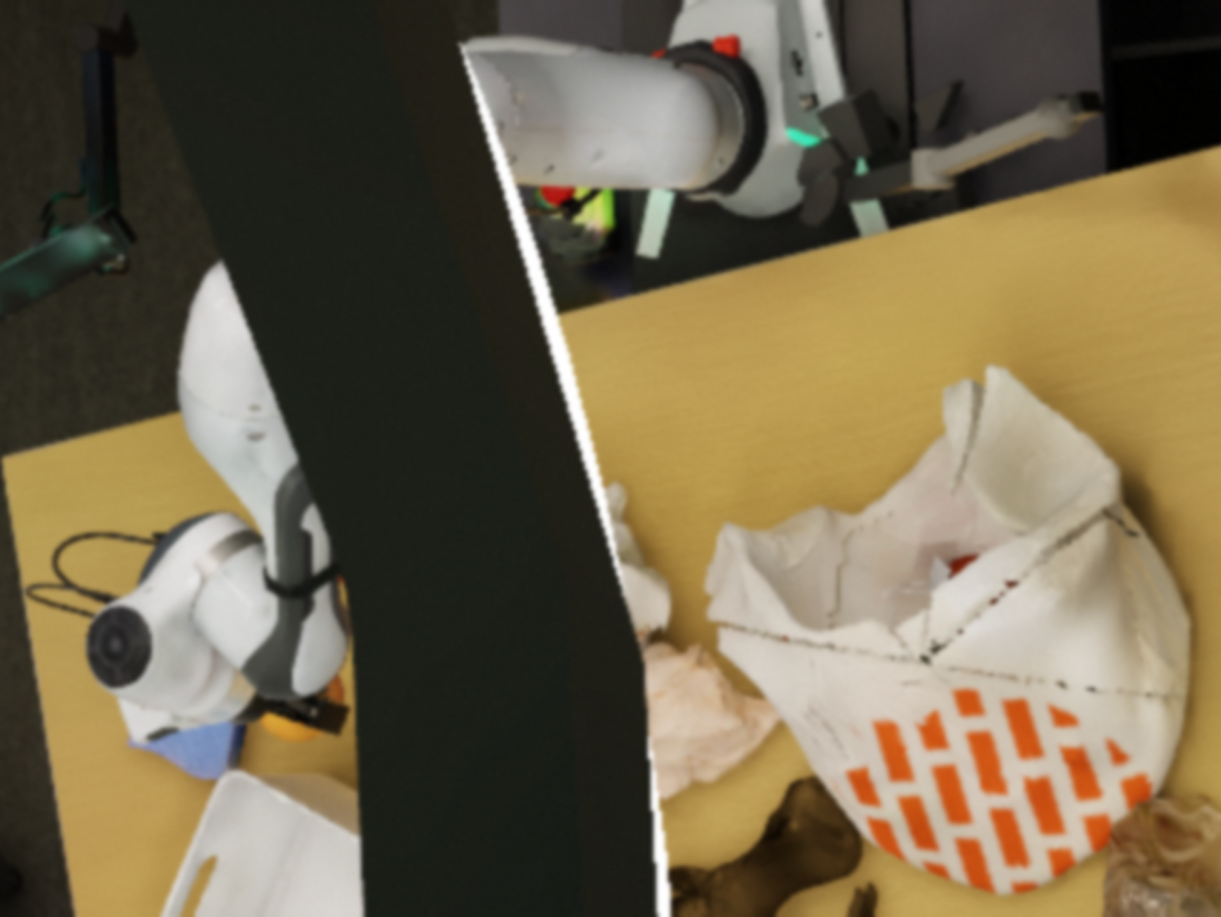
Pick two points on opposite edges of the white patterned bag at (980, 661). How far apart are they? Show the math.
Actual size ≈ 35.6 cm
Opposite edges: (881, 498), (1096, 850)
Size in the image = √((1096 - 881)² + (850 - 498)²) = 412 px
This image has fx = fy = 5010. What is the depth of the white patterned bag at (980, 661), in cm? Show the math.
Distance = focal length · actual size / size in the image = 5010 · 35.6 / 412 = 432.9 cm
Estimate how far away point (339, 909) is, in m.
4.58
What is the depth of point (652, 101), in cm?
414.1
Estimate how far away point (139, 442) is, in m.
4.70
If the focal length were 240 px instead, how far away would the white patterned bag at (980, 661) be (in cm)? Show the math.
Distance = focal length · actual size / size in the image = 240 · 35.6 / 412 = 20.7 cm
